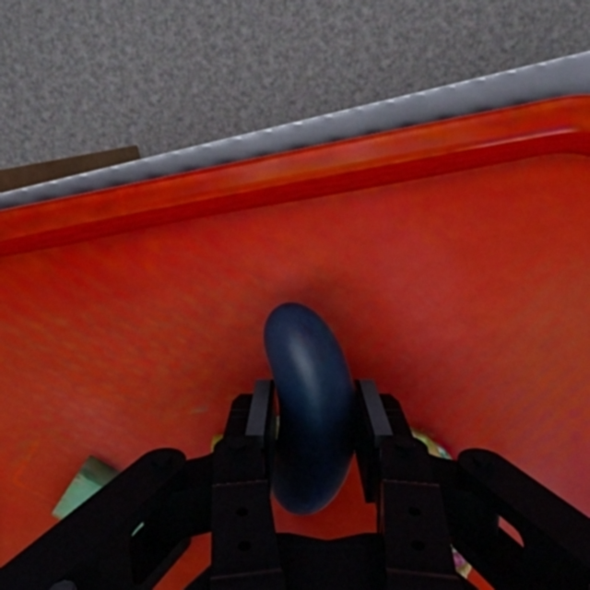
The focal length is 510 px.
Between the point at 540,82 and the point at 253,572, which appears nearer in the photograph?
the point at 253,572

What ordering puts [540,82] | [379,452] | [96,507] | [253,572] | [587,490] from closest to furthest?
[253,572], [96,507], [379,452], [540,82], [587,490]

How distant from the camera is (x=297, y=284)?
20.9cm

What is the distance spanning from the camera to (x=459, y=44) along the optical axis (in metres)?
0.84

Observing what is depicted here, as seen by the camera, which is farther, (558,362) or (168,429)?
(168,429)

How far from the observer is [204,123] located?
0.91m

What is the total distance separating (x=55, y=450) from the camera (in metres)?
0.24

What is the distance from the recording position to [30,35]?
0.87 meters

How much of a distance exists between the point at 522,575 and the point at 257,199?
0.464 feet

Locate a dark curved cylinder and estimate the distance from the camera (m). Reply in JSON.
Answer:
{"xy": [327, 407], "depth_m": 0.155}

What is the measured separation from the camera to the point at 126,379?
0.23 metres

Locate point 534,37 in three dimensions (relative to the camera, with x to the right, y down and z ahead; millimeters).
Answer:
(388, -418, 833)

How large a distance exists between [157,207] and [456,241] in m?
0.11

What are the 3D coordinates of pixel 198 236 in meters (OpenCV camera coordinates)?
(-0.038, -0.023, 0.204)

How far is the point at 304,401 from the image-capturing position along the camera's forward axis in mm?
154

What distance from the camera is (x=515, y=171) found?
0.622 feet

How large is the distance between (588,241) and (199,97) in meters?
0.81
